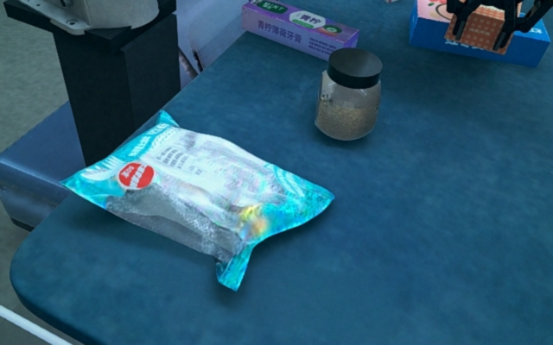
Estimate the camera's range to the spot at 170,133.
(A) 26 centimeters (B) 56 centimeters (C) 119 centimeters
Answer: B
is the purple toothpaste box at pixel 294,21 nearer to camera compared to the clear jar at pixel 352,115
(A) No (B) Yes
Answer: A
Tell me how far it is between the purple toothpaste box at pixel 294,21 and the spot at 170,133.
(A) 32 centimeters (B) 19 centimeters (C) 11 centimeters
Answer: A
What's nearer the camera in this picture, the spot at 162,87 or the spot at 55,115?
(A) the spot at 162,87 (B) the spot at 55,115
Answer: A
If I drew a straight line from the spot at 55,115 to the clear jar at pixel 352,115, how long would it be?
(A) 98 centimeters (B) 46 centimeters
Answer: A
Can you see whether the spot at 112,189 or the spot at 116,78 is farther from the camera?
(A) the spot at 112,189 (B) the spot at 116,78
Answer: B
What is the true 3D distance from the spot at 116,78 to the spot at 162,87?
(A) 17 centimeters (B) 29 centimeters (C) 49 centimeters (D) 10 centimeters
Answer: D
